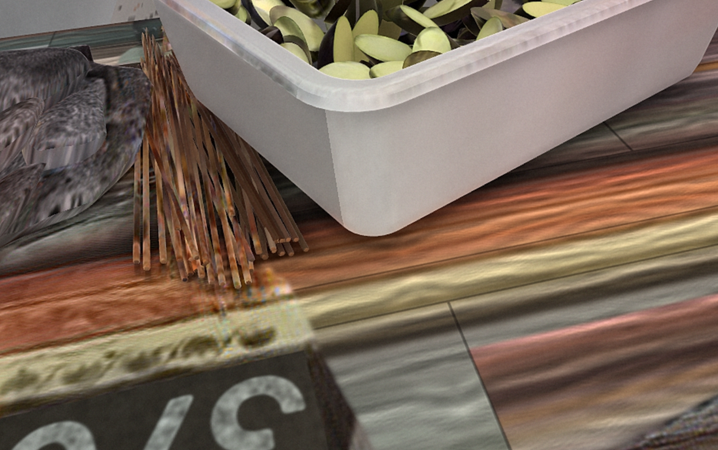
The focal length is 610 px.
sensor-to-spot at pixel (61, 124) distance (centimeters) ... 34.7
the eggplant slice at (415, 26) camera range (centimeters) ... 33.4
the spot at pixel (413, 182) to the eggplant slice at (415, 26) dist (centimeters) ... 11.3
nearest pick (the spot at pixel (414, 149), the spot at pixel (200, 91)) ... spot at pixel (414, 149)
